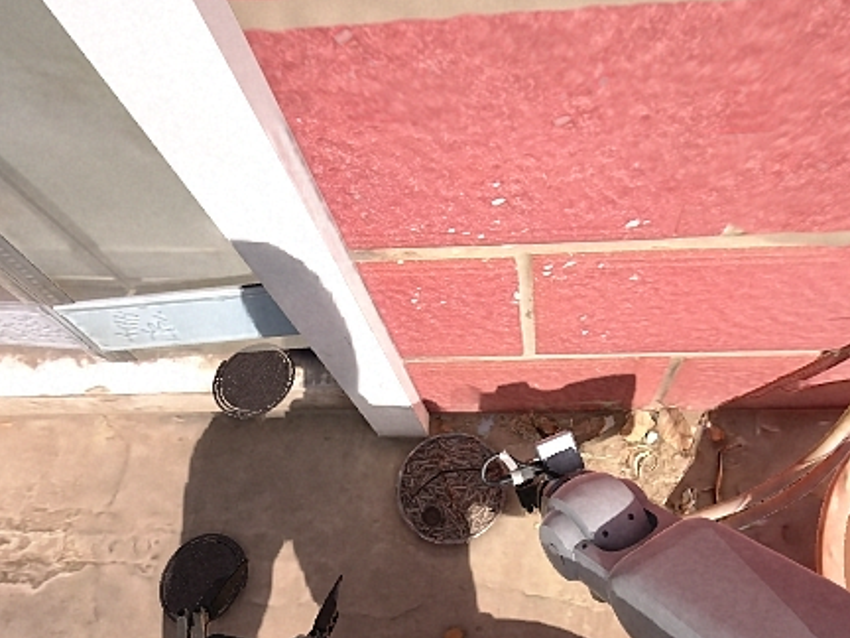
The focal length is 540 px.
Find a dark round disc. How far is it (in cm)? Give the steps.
Position in the image: (260, 386)
Endpoints: (212, 387), (292, 381)
Size in pixels = √((292 − 212)² + (387 − 381)²) = 80 px
Actual size ≈ 12.3 cm
Distance from the camera = focal length × actual size ÷ size in pixels = 540 × 12.3 ÷ 80 = 83.0 cm
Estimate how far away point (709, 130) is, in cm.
37.9
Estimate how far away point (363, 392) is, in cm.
70.5
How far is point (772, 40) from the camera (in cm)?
32.2
